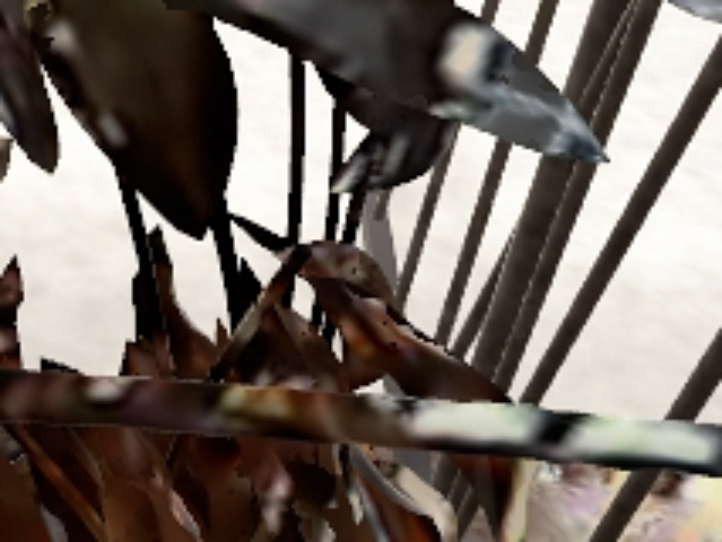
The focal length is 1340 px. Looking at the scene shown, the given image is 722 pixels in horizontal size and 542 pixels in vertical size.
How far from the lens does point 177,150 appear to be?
0.957ft

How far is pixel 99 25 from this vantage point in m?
0.270

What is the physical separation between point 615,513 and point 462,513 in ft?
0.595

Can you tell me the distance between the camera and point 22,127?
30.9 cm

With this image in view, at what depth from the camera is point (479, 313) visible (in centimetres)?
67.7

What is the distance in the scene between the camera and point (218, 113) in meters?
0.288

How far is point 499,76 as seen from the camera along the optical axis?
311mm

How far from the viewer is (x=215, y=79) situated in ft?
0.925

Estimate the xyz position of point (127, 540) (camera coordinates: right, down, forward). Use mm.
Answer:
(-66, 77, 377)

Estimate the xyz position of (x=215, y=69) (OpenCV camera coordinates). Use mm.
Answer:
(-30, -42, 280)

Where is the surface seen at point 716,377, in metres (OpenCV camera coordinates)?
(0.104, 0.032, 0.431)

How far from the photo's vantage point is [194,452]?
0.393m

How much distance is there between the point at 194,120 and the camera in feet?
0.948
